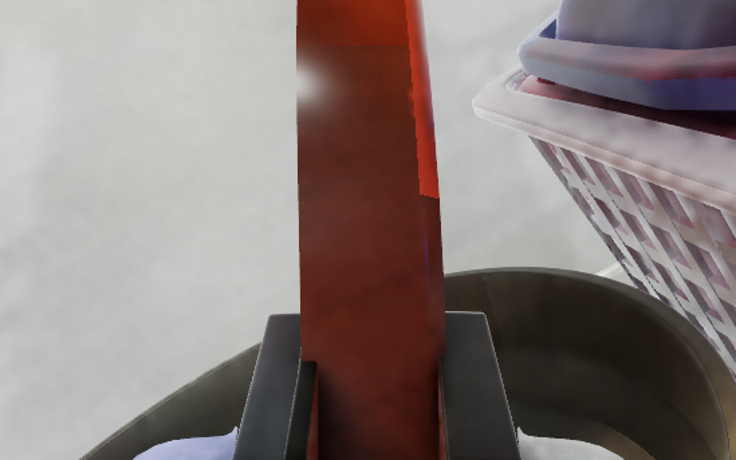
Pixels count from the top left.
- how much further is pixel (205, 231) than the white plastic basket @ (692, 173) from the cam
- 32.2cm
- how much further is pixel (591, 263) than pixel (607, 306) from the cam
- 28.0cm
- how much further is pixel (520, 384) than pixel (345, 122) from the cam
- 18.4cm
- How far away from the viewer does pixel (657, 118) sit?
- 16.8cm
